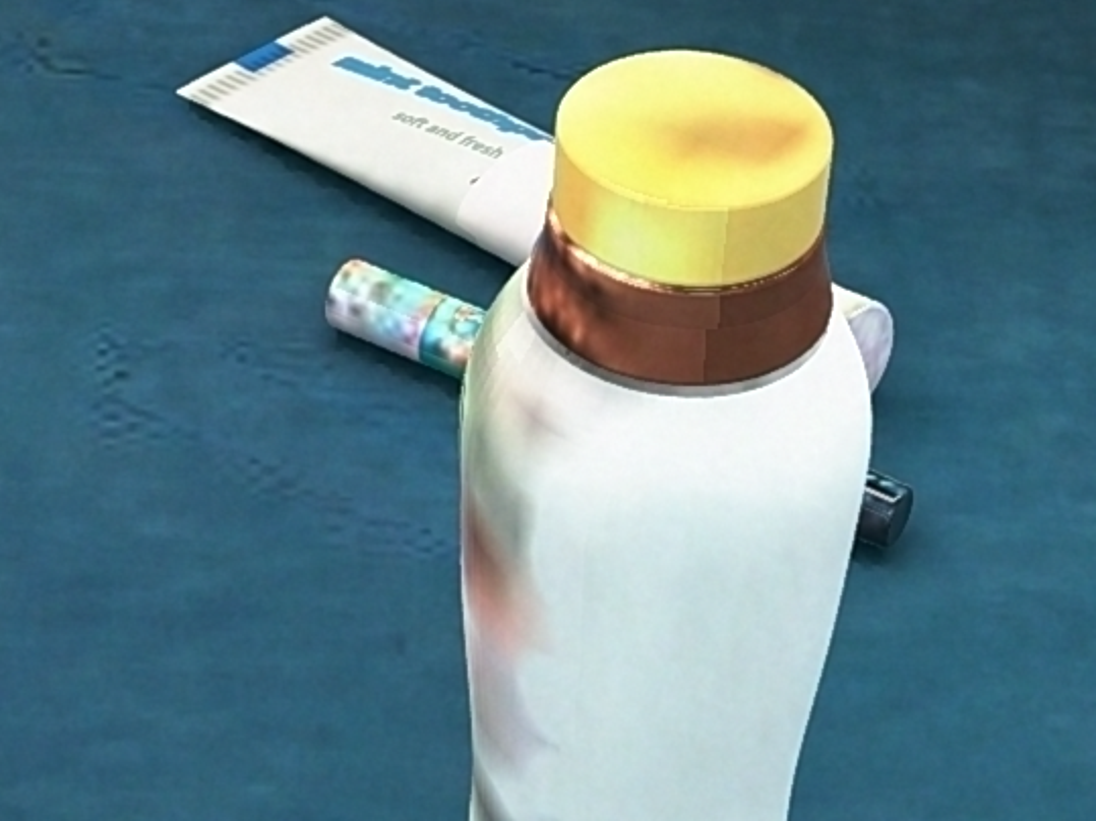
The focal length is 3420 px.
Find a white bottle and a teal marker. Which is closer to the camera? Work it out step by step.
White bottle: at (670, 547), depth ≈ 50.7 cm
Teal marker: at (411, 307), depth ≈ 78.1 cm
Compare the depths: 50.7 < 78.1
Closer: white bottle
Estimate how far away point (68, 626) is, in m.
0.71
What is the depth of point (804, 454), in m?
0.51
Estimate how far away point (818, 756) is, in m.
0.69
